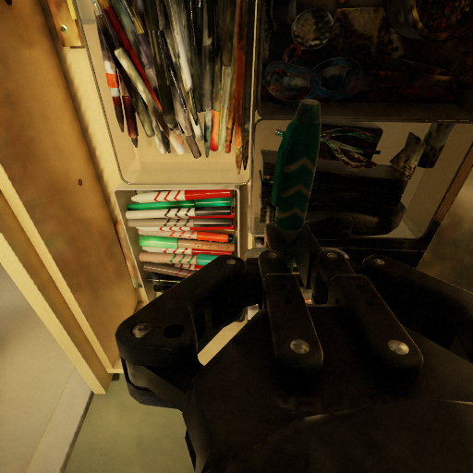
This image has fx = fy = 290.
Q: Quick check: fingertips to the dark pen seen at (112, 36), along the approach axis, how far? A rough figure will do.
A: about 14cm
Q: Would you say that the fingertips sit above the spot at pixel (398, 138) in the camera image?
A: no
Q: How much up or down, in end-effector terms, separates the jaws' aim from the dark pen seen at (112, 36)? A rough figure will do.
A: 13cm up
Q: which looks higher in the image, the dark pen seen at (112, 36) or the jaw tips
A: the dark pen seen at (112, 36)
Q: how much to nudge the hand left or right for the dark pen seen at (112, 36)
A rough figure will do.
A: 14cm to the left
